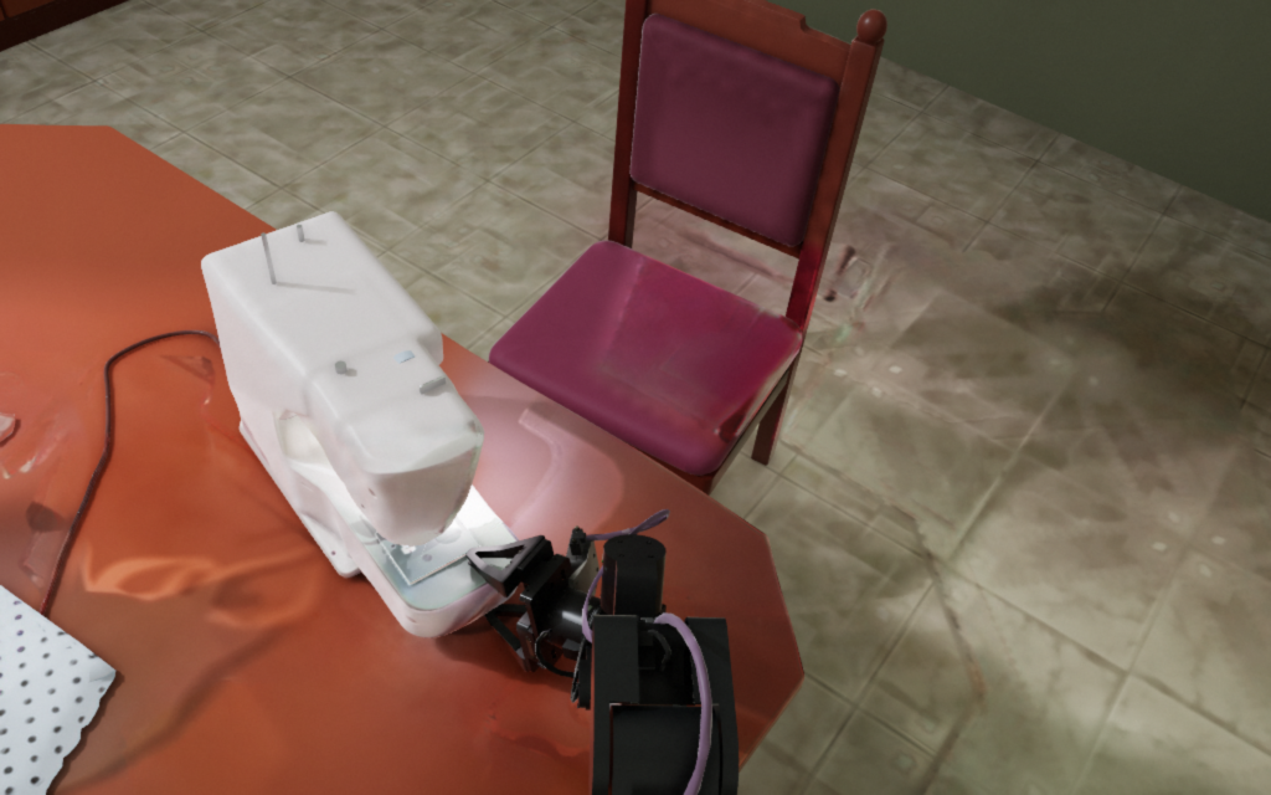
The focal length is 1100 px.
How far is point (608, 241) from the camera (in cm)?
219.2
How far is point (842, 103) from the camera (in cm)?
174.7
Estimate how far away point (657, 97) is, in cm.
189.9
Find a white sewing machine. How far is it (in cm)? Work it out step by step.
Pixel: (309, 405)
Endpoints: (273, 231), (452, 632)
Size in the image = √((452 - 273)² + (632 - 231)²) = 439 px
Physical size ≈ 43.5 cm
Depth = focal length × physical size / size in the image = 1100 × 43.5 / 439 = 109.0 cm
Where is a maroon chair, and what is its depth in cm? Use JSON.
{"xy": [706, 132], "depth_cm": 189.1}
